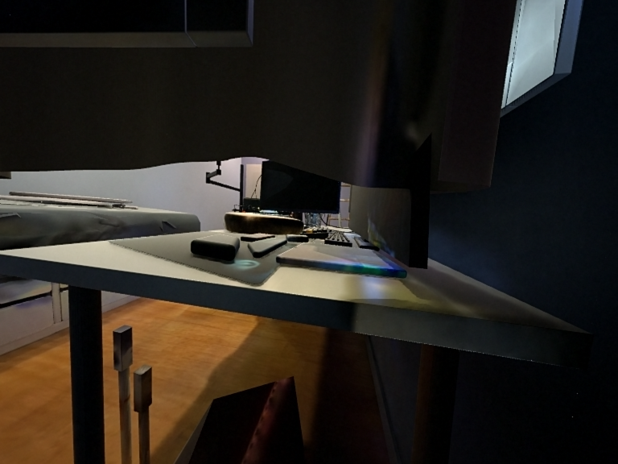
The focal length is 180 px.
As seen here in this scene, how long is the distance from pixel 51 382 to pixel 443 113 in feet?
5.53

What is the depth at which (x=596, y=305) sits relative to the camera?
0.549ft

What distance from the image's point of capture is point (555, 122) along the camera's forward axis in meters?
0.21

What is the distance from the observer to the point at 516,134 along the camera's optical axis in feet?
0.85

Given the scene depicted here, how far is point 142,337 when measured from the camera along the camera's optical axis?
44.83 inches

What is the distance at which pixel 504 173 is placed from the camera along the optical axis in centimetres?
27.2

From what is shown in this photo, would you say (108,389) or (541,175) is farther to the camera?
(108,389)

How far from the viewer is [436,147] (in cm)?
23.0

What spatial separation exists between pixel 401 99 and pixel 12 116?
51.3 cm

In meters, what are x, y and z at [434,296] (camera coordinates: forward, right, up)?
(0.208, 0.144, -0.074)

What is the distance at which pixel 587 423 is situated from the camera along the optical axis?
0.550 feet

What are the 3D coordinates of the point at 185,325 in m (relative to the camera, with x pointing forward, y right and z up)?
(1.289, -0.877, -0.660)

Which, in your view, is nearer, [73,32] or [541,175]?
[73,32]

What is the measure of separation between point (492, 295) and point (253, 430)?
0.69 m

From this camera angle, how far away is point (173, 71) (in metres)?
0.23

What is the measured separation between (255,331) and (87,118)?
131.9 cm

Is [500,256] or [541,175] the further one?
[500,256]
